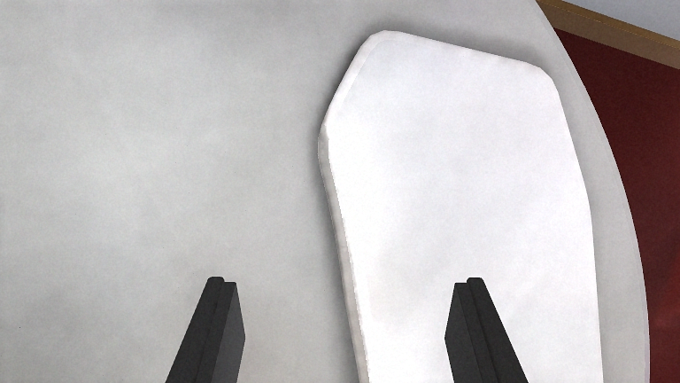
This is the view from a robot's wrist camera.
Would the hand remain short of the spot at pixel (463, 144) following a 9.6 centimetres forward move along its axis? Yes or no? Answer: yes
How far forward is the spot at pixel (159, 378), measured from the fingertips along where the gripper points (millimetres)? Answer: 69 millimetres
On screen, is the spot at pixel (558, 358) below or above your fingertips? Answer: below
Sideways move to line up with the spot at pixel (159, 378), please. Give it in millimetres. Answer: left by 100 millimetres
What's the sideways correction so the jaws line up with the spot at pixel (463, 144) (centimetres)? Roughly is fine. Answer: right by 6 centimetres
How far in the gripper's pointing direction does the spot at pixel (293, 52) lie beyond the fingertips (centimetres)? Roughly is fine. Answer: 15 centimetres
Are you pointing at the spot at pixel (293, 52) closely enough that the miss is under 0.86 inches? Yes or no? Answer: no
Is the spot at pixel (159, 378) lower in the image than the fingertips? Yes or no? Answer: yes
